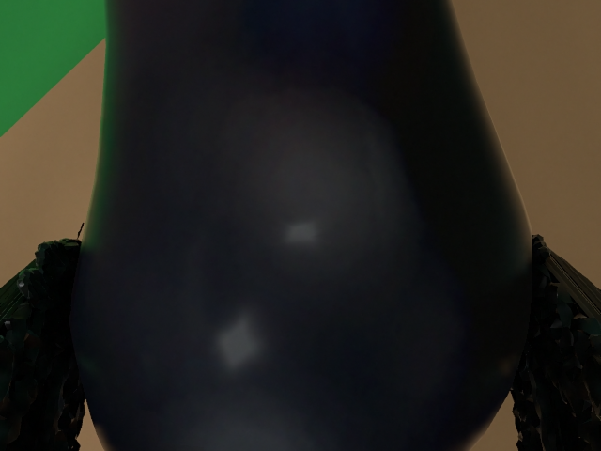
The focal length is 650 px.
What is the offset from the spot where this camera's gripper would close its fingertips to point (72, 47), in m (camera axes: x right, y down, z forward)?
(-0.052, -0.047, 0.042)

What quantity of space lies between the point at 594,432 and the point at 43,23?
137mm

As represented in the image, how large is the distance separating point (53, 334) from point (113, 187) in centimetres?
2.2

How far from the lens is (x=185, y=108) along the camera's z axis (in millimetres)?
83

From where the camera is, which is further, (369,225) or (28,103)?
(28,103)

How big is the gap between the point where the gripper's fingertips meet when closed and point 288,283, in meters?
0.03

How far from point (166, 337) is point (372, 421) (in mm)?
28

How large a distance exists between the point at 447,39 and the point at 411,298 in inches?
1.35

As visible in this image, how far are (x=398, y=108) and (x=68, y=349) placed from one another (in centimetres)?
6.0

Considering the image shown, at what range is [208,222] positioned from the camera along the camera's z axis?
0.260 feet

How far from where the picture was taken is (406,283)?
0.08m

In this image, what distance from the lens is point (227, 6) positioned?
0.08 m

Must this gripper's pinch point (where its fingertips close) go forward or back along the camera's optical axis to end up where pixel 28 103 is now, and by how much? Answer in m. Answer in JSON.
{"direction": "forward", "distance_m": 0.045}

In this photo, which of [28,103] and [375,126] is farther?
[28,103]

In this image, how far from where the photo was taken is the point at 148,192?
0.275ft

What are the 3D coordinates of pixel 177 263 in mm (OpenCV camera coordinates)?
(-15, 5, 80)

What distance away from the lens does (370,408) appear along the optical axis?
3.17 inches

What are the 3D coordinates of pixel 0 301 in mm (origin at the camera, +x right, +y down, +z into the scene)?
(-39, 10, 84)

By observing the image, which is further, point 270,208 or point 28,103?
point 28,103

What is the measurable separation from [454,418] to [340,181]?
0.116 feet

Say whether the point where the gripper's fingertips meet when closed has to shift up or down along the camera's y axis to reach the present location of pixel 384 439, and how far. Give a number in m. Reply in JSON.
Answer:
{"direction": "down", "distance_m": 0.021}

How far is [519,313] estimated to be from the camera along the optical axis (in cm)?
8.9

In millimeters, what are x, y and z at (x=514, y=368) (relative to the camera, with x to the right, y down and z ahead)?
(30, 20, 92)

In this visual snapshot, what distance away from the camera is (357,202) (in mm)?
76

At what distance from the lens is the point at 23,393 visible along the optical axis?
82mm
